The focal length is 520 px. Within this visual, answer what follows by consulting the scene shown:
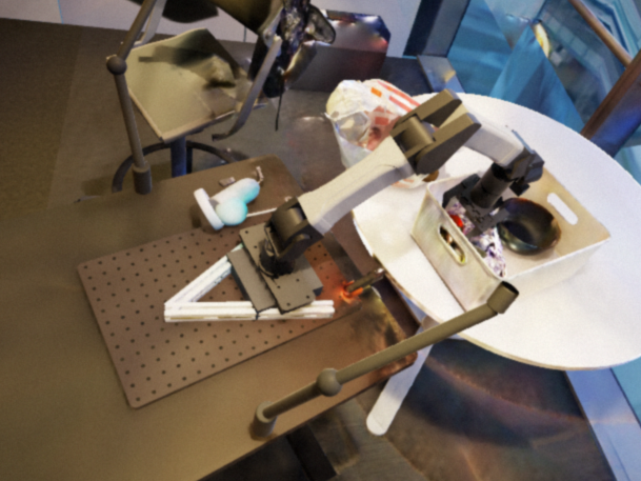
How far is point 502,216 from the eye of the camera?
3.784 ft

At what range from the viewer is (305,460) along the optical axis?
1538 millimetres

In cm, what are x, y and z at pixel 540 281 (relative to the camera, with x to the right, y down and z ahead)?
(51.6, 9.6, 119.3)

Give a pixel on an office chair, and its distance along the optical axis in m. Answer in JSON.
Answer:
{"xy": [268, 4], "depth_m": 1.394}

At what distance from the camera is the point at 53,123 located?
234.0 cm

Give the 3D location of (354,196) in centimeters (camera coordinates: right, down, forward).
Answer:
(5.8, -7.5, 88.0)

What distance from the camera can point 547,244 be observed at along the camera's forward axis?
1.322 metres

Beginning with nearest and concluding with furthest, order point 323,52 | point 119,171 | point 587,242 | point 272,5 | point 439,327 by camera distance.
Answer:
point 439,327
point 587,242
point 272,5
point 119,171
point 323,52

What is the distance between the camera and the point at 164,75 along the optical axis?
1.684 metres

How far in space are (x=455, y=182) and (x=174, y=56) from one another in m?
1.054

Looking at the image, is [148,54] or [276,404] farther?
[148,54]

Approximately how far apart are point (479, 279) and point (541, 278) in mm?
186

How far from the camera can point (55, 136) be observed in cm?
229.6

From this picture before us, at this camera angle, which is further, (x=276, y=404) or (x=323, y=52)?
(x=323, y=52)

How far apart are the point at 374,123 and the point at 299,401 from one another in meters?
1.027

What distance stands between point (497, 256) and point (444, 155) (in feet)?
1.577

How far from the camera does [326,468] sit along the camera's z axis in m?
1.532

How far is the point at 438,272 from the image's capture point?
123.4 centimetres

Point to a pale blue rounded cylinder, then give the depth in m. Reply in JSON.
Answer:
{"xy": [234, 204], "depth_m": 1.081}
